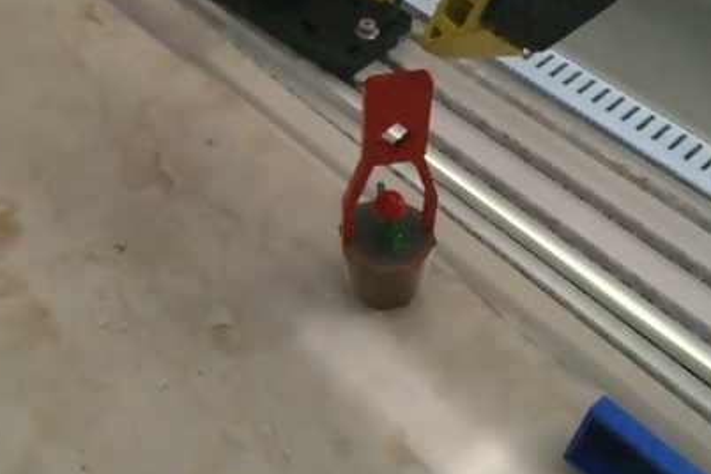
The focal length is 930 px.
Operator: Any idea how wide the pot is? I need it in metres.
Robot: 0.042
Operator: What's the camera depth reading for the pot? I need it in metres.
Robot: 0.428
